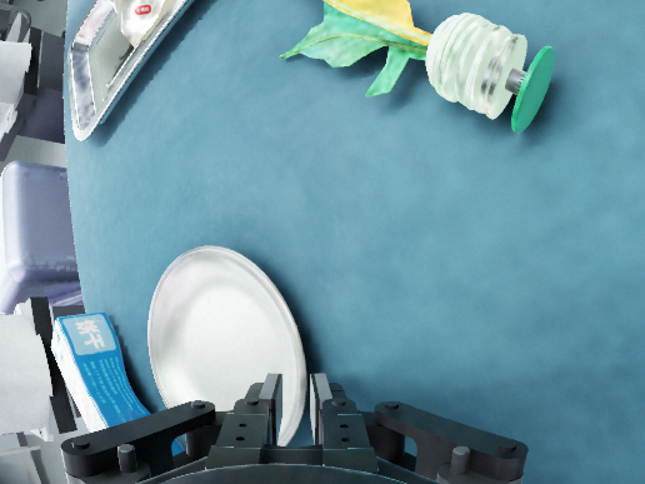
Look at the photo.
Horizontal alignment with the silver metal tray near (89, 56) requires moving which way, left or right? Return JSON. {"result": "left"}
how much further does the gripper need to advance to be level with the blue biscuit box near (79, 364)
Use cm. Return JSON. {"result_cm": 10.2}
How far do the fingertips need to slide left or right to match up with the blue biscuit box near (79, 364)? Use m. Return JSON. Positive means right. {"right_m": -0.171}
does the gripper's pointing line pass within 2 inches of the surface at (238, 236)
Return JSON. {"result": false}
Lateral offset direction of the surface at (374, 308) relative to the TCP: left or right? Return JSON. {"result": "right"}
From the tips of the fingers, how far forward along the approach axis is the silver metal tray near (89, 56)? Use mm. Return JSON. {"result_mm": 214}
